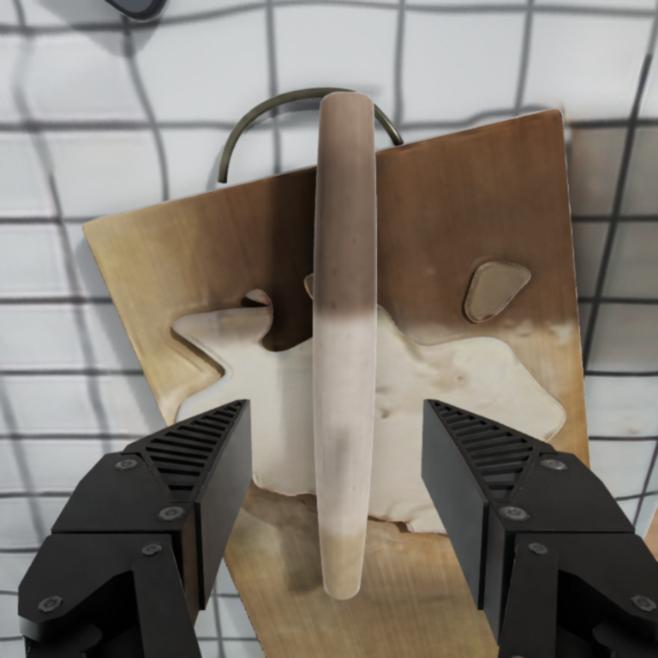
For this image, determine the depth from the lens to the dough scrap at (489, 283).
8.3 inches
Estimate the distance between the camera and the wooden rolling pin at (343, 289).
7.2 inches
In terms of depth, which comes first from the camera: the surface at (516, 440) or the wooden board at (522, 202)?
the surface at (516, 440)
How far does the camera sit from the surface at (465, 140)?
7.6 inches
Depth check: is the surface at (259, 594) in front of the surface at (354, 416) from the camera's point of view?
nope
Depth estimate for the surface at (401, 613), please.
11.2 inches
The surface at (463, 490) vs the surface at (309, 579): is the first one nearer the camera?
yep
